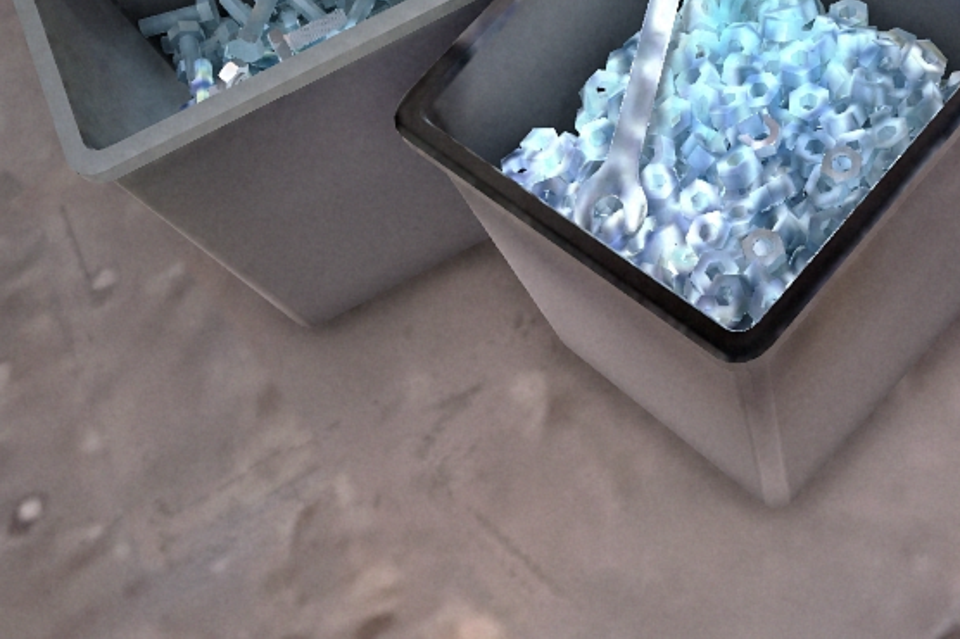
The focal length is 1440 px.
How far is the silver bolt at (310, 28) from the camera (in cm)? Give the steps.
True size ≈ 2.5 cm
Endpoints: (272, 47), (344, 12)
Size in pixels = √((344 − 272)² + (47 − 12)²) = 80 px
Depth = focal length × true size ÷ size in pixels = 1440 × 2.5 ÷ 80 = 45.0 cm
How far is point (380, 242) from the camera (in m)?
0.446
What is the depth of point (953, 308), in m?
0.426
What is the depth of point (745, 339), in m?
0.300
